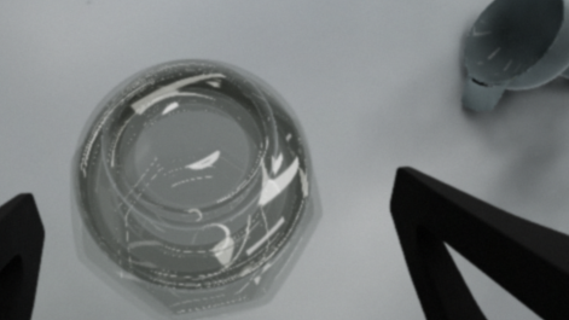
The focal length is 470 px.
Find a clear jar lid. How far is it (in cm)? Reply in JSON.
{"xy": [224, 186], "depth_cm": 15.3}
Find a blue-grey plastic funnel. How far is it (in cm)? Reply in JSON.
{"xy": [521, 54], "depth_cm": 36.9}
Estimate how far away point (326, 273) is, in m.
0.312
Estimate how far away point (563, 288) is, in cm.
6.6
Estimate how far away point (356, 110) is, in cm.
35.9
